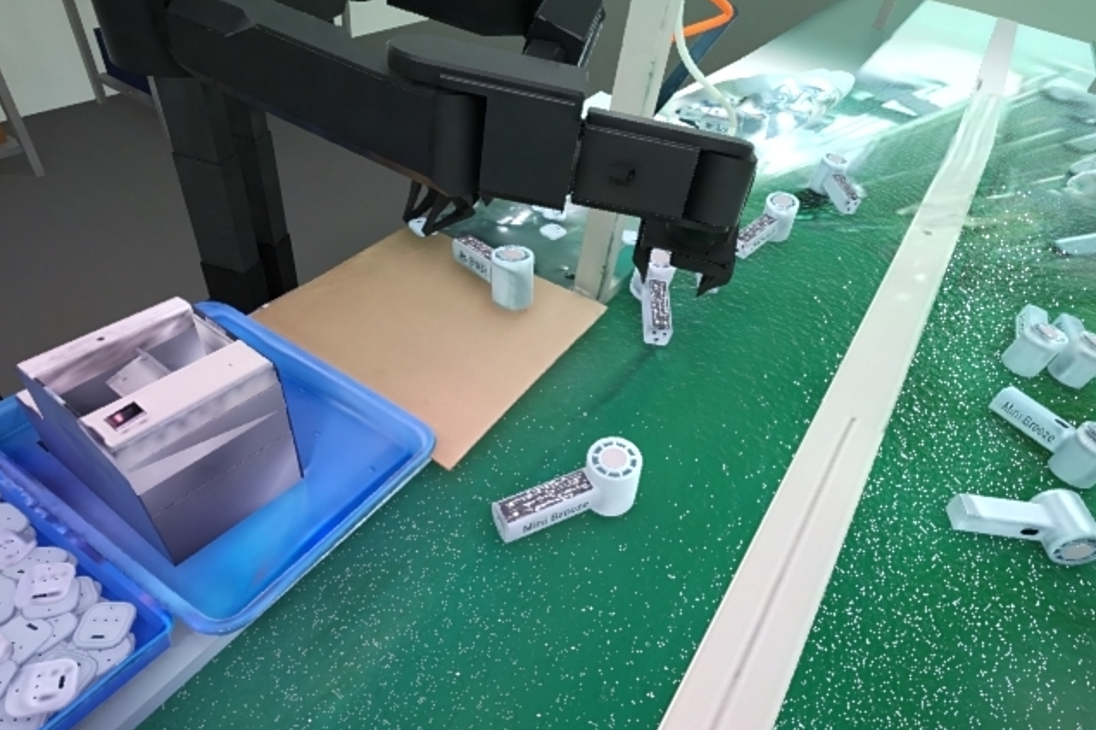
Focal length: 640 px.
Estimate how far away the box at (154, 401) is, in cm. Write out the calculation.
True size ≈ 18.2 cm
Opposite edges: (103, 328), (239, 522)
Apparent size = √((239 - 103)² + (522 - 328)²) = 237 px
Depth = focal length × true size / apparent size = 640 × 18.2 / 237 = 49.1 cm
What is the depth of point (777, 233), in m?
1.087
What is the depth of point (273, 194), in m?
1.088
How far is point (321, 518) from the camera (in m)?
0.564
